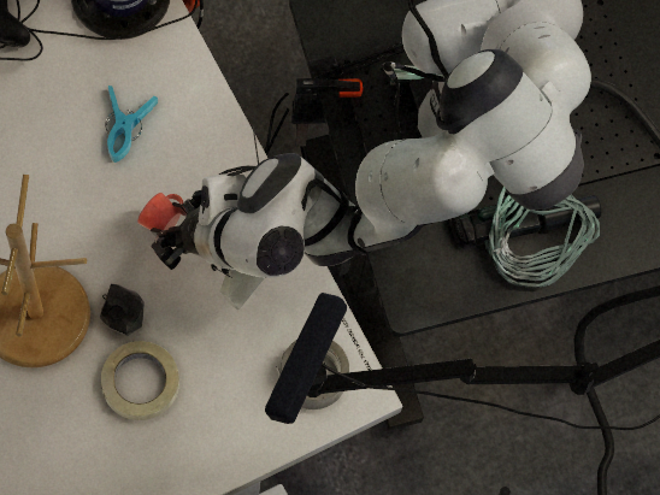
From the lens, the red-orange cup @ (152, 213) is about 9.2 feet away.
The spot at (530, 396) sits 11.9 feet from the camera.
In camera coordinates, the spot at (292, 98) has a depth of 12.5 feet.
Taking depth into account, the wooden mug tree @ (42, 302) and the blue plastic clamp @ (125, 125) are 1.0 feet apart.
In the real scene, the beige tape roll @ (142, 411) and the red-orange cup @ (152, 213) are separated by 1.0 feet, point to point.
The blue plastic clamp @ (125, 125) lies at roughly 9.7 feet from the camera.
